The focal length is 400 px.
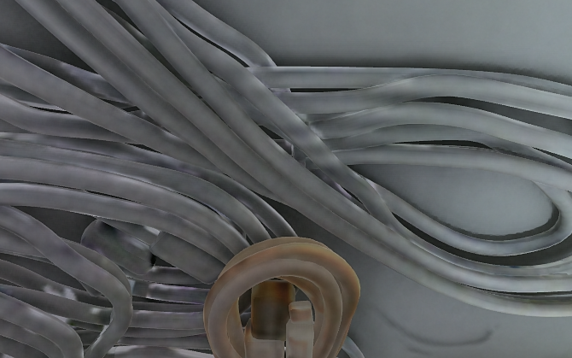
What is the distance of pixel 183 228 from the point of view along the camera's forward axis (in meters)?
0.072

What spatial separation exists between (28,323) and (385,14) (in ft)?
0.263

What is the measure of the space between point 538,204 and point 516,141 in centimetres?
3.7

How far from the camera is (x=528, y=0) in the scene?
0.069 m

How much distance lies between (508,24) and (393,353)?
100mm

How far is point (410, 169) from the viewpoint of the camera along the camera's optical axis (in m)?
0.087

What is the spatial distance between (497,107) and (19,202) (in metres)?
0.087

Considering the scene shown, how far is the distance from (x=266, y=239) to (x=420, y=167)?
0.037m

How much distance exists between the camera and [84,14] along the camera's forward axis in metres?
0.050

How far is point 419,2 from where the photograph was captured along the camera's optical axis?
0.222ft

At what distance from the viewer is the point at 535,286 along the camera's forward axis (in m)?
0.092

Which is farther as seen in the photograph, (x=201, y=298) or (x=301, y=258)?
(x=201, y=298)

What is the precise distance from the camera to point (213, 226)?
72mm

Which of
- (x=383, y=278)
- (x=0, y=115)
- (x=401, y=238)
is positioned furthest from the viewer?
(x=383, y=278)

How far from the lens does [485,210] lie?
0.096 metres

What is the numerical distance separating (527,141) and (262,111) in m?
0.044

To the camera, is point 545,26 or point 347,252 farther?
point 347,252

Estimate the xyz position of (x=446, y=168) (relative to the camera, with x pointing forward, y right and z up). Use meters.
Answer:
(0.088, 0.034, 0.002)

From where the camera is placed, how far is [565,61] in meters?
0.076

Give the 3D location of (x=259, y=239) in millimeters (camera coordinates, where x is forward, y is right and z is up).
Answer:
(75, -5, -11)

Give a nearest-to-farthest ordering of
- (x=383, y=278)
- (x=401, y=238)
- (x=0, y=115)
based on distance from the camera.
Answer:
(x=0, y=115) → (x=401, y=238) → (x=383, y=278)

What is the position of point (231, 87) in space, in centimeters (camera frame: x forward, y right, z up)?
(6.3, -0.8, 1.4)
